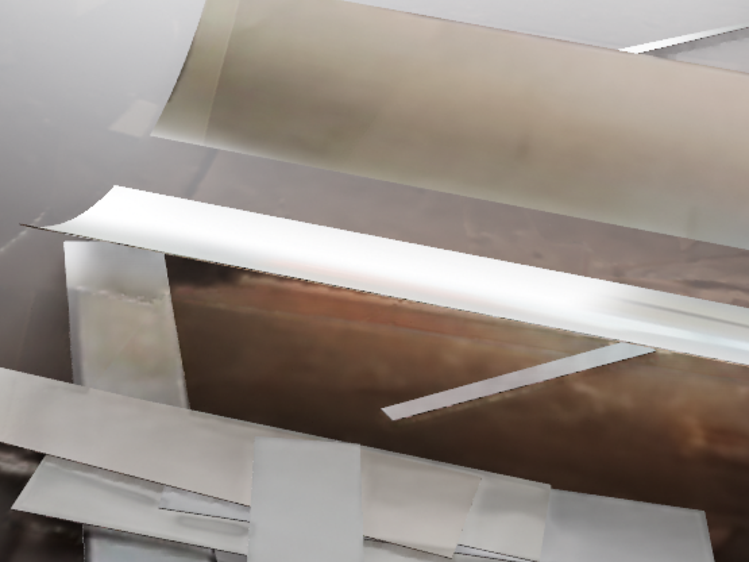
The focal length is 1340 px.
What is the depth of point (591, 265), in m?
0.382
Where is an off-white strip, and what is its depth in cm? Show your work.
Location: (130, 514)
Edges: (28, 482), (249, 526)
Size in pixels = √((249 − 28)² + (526 − 482)²) = 225 px
Real size ≈ 4.8 cm
Distance from the camera = focal length × real size / size in pixels = 1340 × 4.8 / 225 = 28.6 cm
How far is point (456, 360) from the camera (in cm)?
33.8
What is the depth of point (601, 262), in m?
0.383
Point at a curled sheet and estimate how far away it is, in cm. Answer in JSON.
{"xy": [672, 138], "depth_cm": 42.7}
